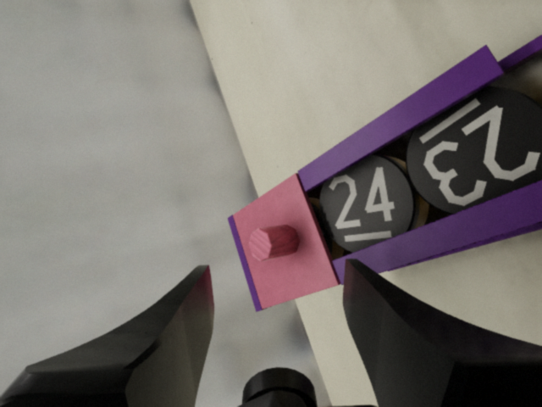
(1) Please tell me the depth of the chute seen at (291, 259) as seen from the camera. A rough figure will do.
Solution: approx. 17 centimeters
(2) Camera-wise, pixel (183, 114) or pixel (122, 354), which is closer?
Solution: pixel (122, 354)
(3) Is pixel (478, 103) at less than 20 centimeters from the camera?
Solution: yes
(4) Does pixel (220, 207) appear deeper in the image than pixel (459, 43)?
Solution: yes
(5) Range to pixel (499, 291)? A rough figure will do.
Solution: approx. 19 centimeters
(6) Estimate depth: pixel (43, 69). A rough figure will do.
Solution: approx. 45 centimeters
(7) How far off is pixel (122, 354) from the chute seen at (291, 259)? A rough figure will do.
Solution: approx. 12 centimeters
